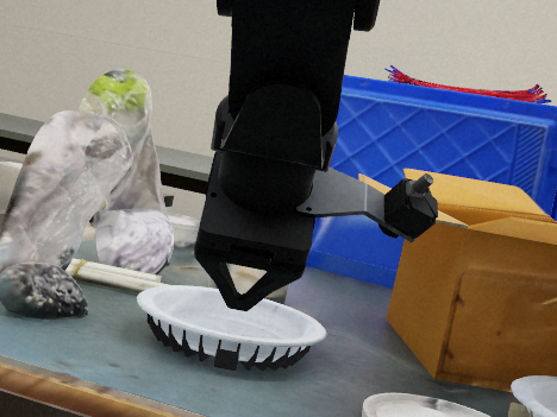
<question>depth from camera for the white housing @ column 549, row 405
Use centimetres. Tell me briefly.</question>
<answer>Around 65.9 cm.</answer>
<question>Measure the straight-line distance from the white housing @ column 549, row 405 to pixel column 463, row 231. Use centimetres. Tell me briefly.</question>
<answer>Estimated: 16.0 cm.</answer>
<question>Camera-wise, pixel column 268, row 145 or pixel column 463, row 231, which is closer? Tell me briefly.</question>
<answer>Should be pixel column 268, row 145.</answer>
